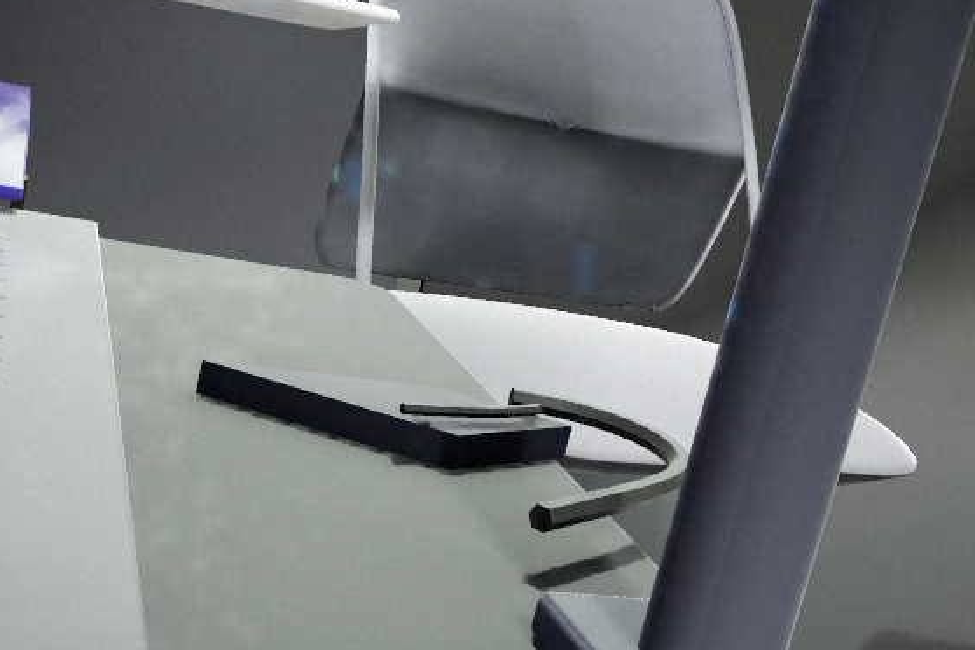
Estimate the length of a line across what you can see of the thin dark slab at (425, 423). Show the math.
Actual size ~ 12.5 cm
Edge pixels: (202, 360), (551, 459)
Size in the image = sqrt((551 - 202)**2 + (459 - 360)**2) = 363 px
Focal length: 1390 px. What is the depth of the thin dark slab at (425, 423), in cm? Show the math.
Depth = focal length * actual size / size in the image = 1390 * 12.5 / 363 = 47.9 cm
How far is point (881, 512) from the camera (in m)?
2.40
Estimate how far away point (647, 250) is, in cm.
165.5
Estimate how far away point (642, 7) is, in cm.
159.7
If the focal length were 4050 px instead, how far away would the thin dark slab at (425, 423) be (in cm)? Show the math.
Depth = focal length * actual size / size in the image = 4050 * 12.5 / 363 = 139.5 cm
